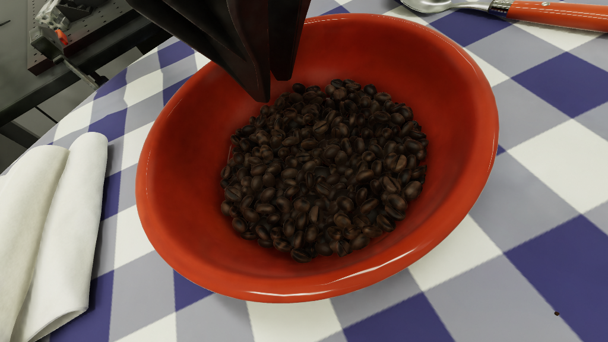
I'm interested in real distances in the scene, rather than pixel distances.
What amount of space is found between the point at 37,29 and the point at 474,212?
1.512 feet

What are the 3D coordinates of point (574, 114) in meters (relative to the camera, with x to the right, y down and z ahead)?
(0.151, -0.031, 0.150)

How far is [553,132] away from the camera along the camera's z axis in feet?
0.48

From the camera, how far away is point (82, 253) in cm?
16.6

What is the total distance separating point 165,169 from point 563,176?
0.659 ft

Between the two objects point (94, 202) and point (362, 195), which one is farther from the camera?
point (94, 202)

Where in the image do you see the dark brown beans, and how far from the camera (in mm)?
(305,203), 136 mm

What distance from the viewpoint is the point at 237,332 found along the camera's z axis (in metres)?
0.13

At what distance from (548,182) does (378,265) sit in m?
0.12

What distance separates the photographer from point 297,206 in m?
0.14

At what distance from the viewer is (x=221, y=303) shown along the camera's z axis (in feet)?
0.46

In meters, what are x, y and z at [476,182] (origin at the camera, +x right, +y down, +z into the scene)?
(0.055, 0.004, 0.086)

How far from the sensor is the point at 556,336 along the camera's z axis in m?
0.10

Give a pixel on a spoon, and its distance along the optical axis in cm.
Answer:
[577, 15], 17.5 cm

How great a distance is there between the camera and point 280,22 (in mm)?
127

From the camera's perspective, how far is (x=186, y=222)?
0.12 m

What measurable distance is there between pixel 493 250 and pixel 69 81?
0.47 metres

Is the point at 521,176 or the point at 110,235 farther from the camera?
the point at 110,235

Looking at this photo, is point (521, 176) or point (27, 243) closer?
point (521, 176)
